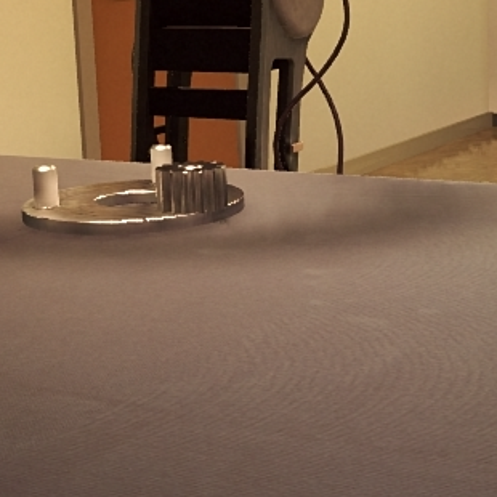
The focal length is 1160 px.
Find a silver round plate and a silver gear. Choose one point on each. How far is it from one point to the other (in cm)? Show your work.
Silver round plate: at (79, 209), depth: about 70.2 cm
Silver gear: at (202, 188), depth: about 67.7 cm
Offset in the image plane: about 8.0 cm
Depth offset = 70.2 - 67.7 = 2.5 cm
Distance = sqrt(offset in the image plane^2 + depth offset^2) = sqrt(8.0^2 + 2.5^2) = 8.4 cm
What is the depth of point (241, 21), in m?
1.23
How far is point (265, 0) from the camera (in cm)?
119.6
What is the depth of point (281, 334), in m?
0.47
